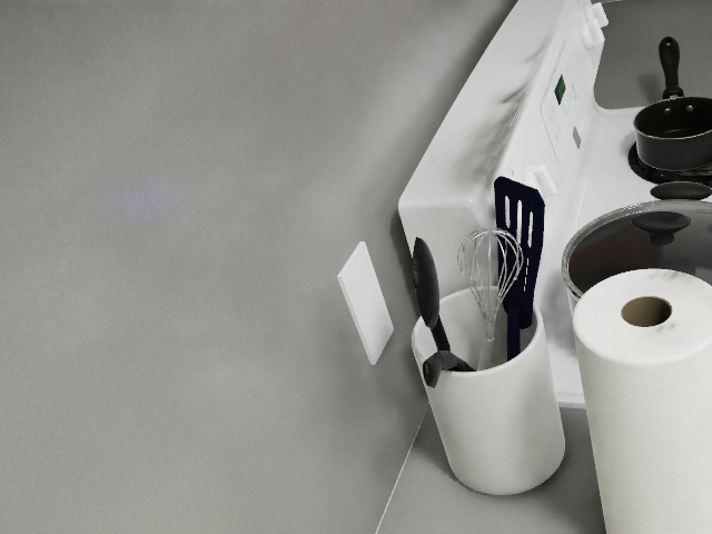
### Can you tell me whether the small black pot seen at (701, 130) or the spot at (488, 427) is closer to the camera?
I'd say the spot at (488, 427).

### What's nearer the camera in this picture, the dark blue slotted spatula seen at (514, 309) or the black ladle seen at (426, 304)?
The black ladle is the nearer one.

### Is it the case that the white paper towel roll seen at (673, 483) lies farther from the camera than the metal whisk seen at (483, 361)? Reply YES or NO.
NO.

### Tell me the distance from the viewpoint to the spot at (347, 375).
Its depth is about 31.1in.

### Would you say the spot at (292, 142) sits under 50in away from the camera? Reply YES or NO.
YES.

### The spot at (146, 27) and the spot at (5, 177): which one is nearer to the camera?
The spot at (5, 177) is in front.

